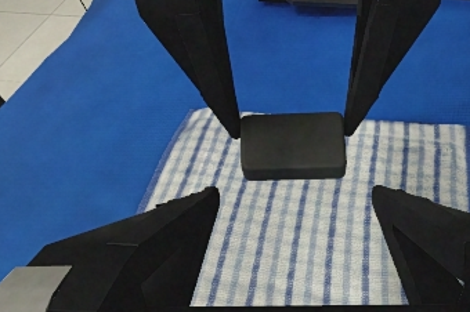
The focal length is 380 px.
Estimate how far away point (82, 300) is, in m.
0.08
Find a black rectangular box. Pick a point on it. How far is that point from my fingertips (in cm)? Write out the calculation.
Where the fingertips would meet: pixel (295, 196), depth ≈ 16.5 cm
Black rectangular box: pixel (297, 135), depth ≈ 19.8 cm
Ahead = object depth - fingertip depth = 19.8 - 16.5 = 3.3 cm
Right of the fingertips ≈ 0.2 cm
Down from the fingertips ≈ -2.9 cm
Distance = √(ahead² + right² + down²) = √(3.3² + 0.2² + (-2.9)²) = 4.4 cm
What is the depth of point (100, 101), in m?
0.41
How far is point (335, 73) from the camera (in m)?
0.42
